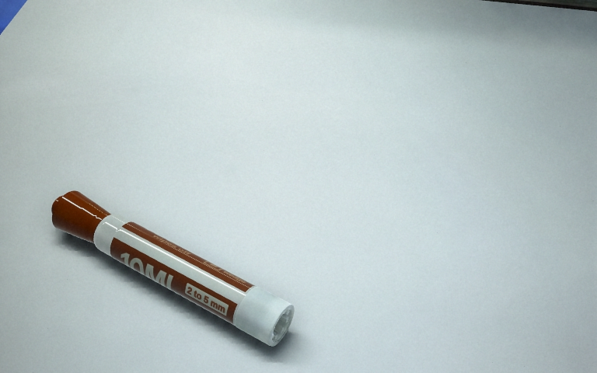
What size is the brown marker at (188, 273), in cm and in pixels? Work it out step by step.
Real size ≈ 9.2 cm
Endpoints: (98, 224), (288, 329)
Apparent size = √((288 − 98)² + (329 − 224)²) = 217 px
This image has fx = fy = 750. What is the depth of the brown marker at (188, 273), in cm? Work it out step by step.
Distance from the camera = focal length × real size / apparent size = 750 × 9.2 / 217 = 31.8 cm
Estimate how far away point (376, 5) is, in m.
0.580
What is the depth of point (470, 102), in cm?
47.1
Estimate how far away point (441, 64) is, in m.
0.508
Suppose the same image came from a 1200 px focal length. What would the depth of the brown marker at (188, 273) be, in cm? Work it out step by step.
Distance from the camera = focal length × real size / apparent size = 1200 × 9.2 / 217 = 50.9 cm
